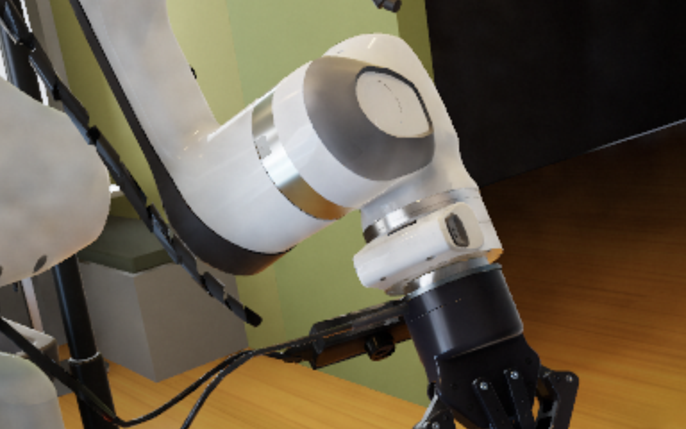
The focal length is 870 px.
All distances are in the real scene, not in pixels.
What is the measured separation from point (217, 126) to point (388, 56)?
5.11 inches

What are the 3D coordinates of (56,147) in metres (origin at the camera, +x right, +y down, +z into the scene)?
(-0.174, -0.040, 0.523)

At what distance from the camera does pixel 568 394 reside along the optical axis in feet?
1.967

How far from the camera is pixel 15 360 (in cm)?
52.8

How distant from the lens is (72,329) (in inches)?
33.60

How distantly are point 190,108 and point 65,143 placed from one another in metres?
0.103

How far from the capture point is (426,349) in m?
0.586

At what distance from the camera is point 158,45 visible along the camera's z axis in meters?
0.596

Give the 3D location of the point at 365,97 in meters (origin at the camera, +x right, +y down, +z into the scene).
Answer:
(0.013, -0.070, 0.532)

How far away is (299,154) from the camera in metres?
0.524

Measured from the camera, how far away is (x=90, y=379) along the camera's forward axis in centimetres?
86.2

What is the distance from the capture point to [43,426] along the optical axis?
0.511 m

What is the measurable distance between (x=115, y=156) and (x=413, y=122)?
0.200m

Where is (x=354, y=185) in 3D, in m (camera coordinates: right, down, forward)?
(0.007, -0.018, 0.531)

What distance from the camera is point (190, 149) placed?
0.587m
